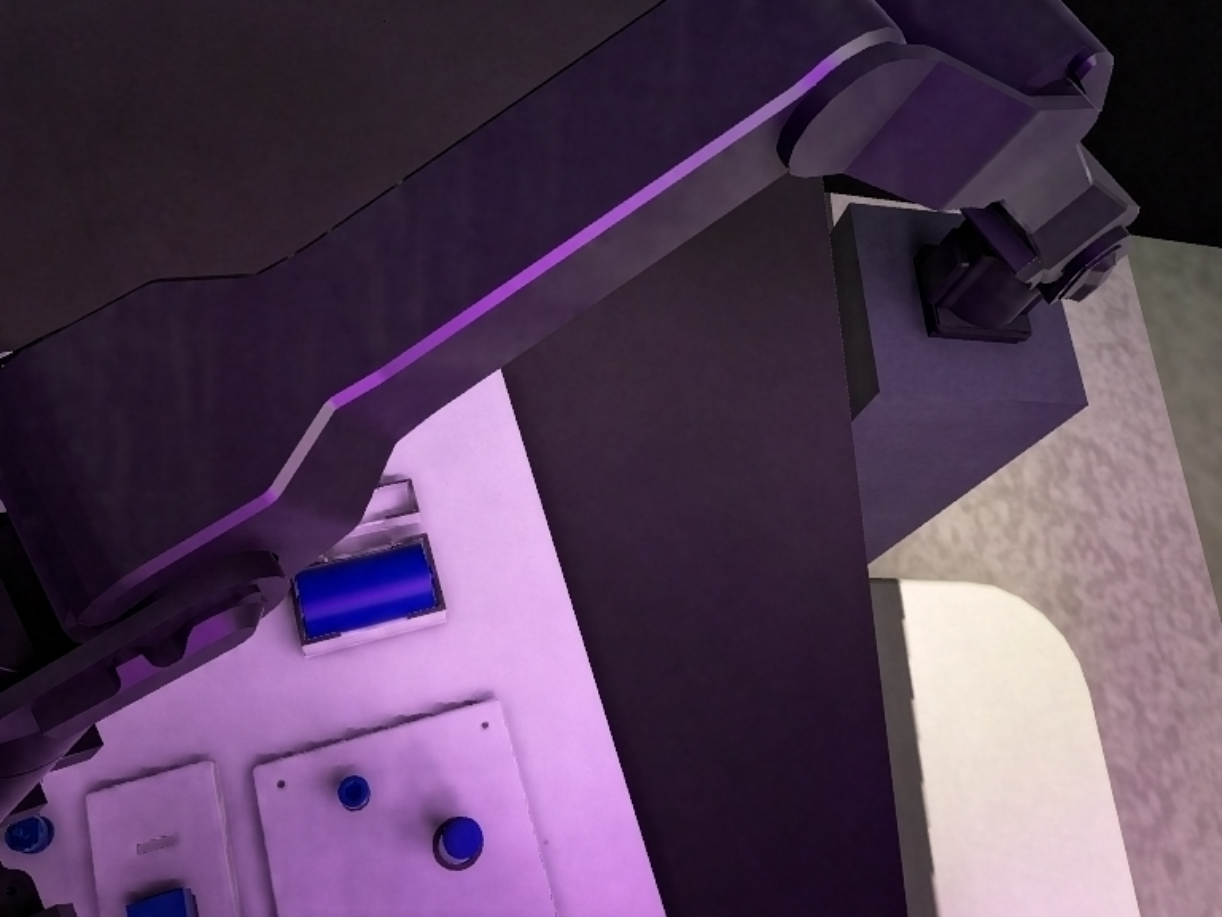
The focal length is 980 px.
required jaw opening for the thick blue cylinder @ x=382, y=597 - 0.032m
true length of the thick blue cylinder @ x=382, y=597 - 0.058m
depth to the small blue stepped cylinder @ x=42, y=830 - 0.392m
